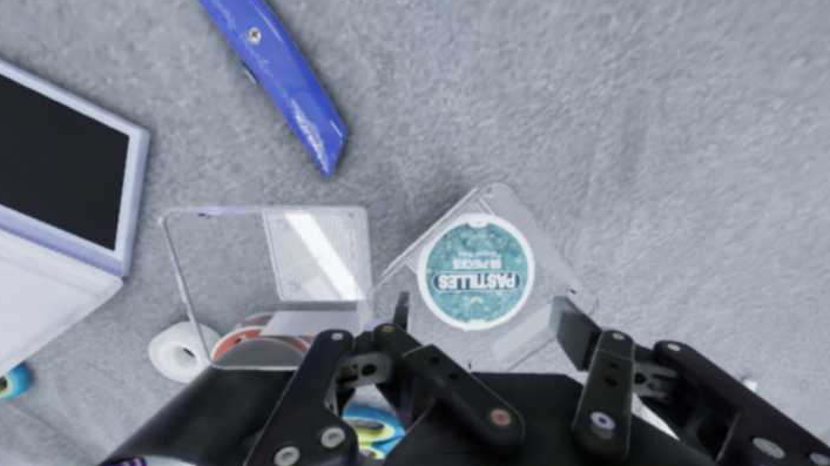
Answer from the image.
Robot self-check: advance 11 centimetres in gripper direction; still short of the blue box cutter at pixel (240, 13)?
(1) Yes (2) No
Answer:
2
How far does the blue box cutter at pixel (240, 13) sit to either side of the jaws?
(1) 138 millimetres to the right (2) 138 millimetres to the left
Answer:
2
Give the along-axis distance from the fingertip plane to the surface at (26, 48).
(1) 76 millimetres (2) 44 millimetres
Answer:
1
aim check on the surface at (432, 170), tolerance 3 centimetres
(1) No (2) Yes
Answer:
1
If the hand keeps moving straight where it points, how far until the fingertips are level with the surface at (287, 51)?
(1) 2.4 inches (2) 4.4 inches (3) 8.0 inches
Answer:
1
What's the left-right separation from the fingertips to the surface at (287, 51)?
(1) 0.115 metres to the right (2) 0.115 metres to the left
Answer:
2
